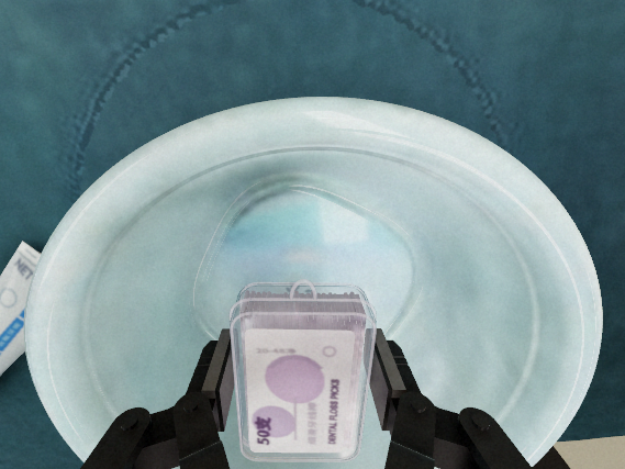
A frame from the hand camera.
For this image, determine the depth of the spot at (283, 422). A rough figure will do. 15 cm
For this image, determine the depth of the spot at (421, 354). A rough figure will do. 24 cm
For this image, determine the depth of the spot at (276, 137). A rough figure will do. 10 cm
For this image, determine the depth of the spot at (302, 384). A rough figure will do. 14 cm
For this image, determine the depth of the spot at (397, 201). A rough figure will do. 19 cm
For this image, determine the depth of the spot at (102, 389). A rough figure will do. 16 cm
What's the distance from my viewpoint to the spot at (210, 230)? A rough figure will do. 21 cm
